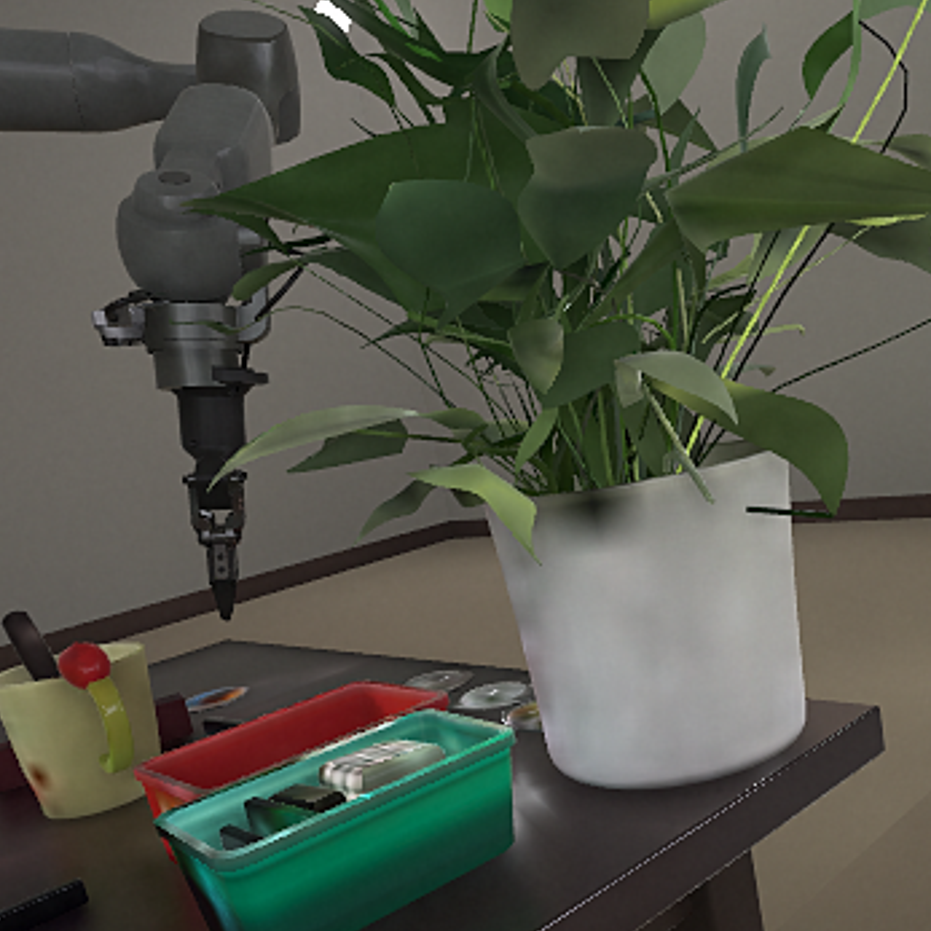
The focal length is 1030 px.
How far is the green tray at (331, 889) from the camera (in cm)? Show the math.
True span ≈ 14.7 cm
Edges: (196, 901), (512, 775)
Apparent span = √((512 − 196)² + (901 − 775)²) = 340 px
Distance = focal length × true span / apparent span = 1030 × 14.7 / 340 = 44.5 cm
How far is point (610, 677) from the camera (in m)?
0.521
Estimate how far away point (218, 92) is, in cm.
89.2
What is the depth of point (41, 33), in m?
0.958
